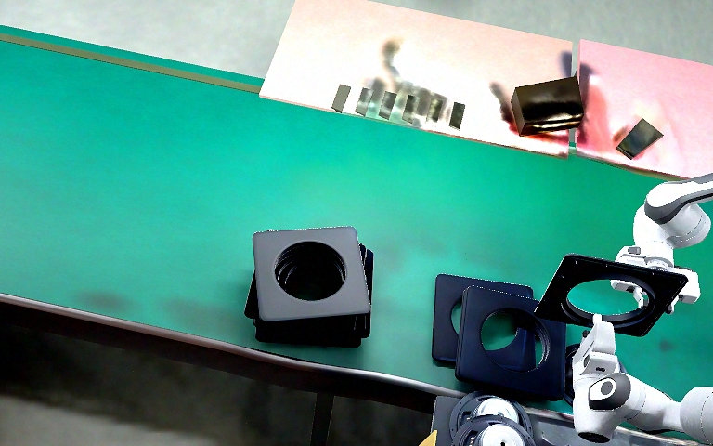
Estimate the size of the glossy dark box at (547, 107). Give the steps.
Physical span ≈ 22.9 cm
Opposite edges: (513, 113), (582, 101)
Span in pixels = √((582 − 513)² + (113 − 101)²) = 70 px
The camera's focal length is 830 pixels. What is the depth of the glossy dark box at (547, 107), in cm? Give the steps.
Depth = focal length × physical span ÷ span in pixels = 830 × 22.9 ÷ 70 = 271.5 cm
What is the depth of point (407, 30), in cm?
297.6
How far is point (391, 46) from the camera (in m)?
2.910
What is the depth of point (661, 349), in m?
2.258
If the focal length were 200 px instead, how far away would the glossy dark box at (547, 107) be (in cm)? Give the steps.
Depth = focal length × physical span ÷ span in pixels = 200 × 22.9 ÷ 70 = 65.4 cm
